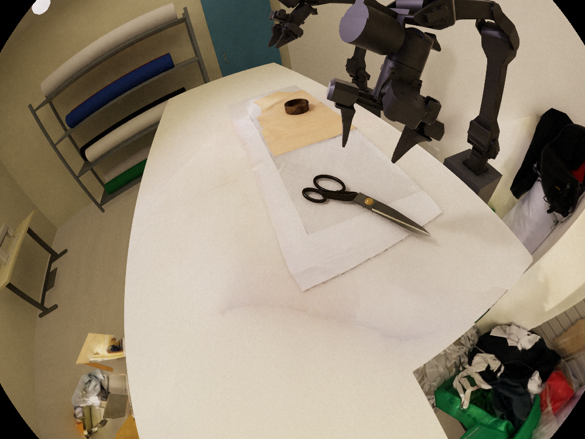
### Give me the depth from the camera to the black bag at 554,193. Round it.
Its depth is about 47 cm.

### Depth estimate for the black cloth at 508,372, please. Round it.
Roughly 59 cm.

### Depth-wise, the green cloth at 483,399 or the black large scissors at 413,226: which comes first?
The black large scissors are closer to the camera.

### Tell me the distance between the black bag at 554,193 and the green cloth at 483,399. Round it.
Best guess: 97 cm.

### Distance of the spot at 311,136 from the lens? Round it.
Estimated at 68 cm.

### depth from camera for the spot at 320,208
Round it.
49 cm.

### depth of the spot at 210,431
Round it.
Estimated at 24 cm.

